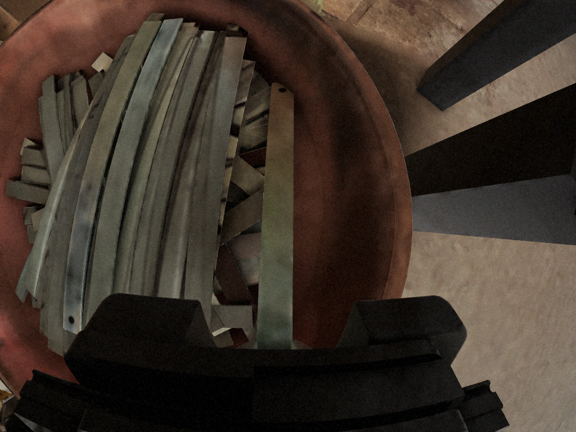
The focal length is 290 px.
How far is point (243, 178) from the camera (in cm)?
23.9
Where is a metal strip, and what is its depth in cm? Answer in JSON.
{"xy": [269, 280], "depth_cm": 16.7}
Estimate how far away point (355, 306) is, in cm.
4.9
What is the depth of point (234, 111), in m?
0.216
